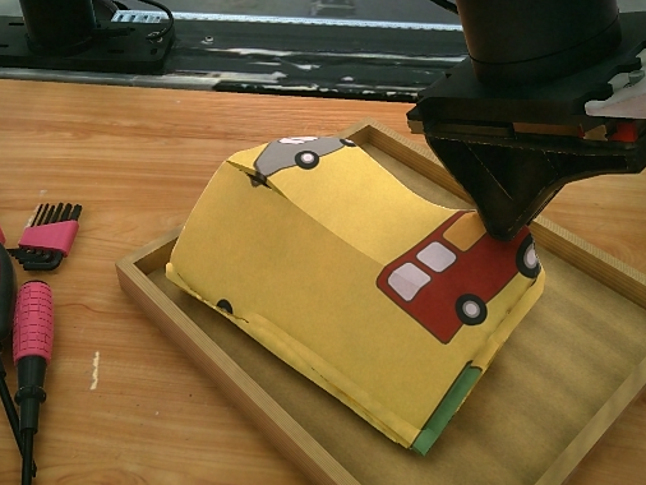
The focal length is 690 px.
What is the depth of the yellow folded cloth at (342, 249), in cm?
36.7
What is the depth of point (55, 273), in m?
0.452
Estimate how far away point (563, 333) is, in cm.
40.4
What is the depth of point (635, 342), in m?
0.399
